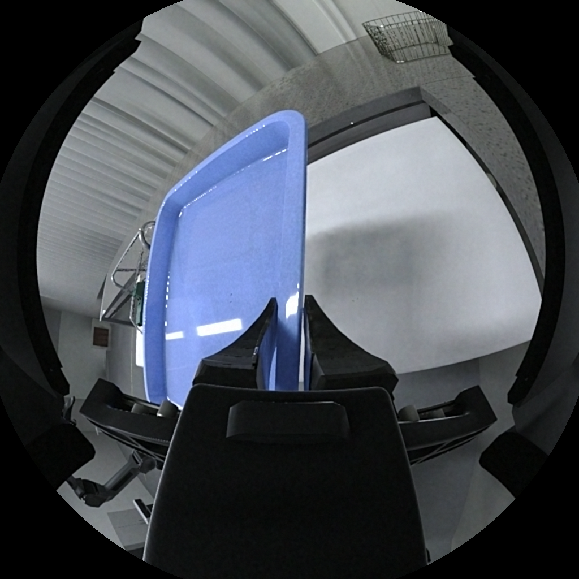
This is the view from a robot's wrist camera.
- Please identify which of the silver mesh rack at (147, 224) and the point at (289, 307) is nearest the camera.
A) the point at (289, 307) B) the silver mesh rack at (147, 224)
- A) the point at (289, 307)
- What's the depth of the point at (270, 309) in this frame?
A) 6.5 inches B) 4.3 inches
- B) 4.3 inches
- Need depth of the point at (308, 50) from the camera.
A) 17.5 inches B) 33.3 inches
- A) 17.5 inches
